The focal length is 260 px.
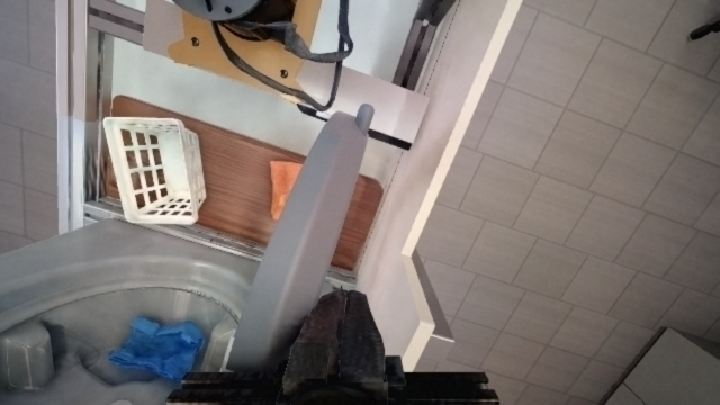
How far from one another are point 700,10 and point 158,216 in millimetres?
2019

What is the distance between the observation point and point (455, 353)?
1.590 m

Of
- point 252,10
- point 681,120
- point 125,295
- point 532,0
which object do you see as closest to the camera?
point 252,10

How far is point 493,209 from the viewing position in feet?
4.352

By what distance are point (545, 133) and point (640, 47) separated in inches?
19.31

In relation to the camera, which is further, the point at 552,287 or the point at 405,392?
the point at 552,287

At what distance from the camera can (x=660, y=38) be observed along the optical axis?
1.100 metres

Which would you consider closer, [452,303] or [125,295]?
[125,295]

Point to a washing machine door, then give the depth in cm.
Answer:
[295,249], 10.0 cm

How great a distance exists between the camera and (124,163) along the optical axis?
36.0 cm

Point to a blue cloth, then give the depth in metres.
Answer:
(155, 347), 0.350 metres

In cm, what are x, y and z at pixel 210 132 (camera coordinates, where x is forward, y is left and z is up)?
(39.9, 23.1, 10.9)

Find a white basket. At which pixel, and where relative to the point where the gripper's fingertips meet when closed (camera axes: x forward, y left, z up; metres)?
[174,156], offset (0.284, 0.287, 0.127)

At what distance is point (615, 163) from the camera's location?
49.18 inches

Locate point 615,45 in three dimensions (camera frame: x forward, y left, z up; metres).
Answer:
(1.110, -1.104, 0.677)

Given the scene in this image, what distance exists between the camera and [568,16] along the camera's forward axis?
1083 mm

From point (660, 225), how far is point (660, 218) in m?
0.039

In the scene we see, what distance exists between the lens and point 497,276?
1.433 metres

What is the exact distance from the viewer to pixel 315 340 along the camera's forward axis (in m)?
0.088

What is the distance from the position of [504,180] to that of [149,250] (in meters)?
1.384
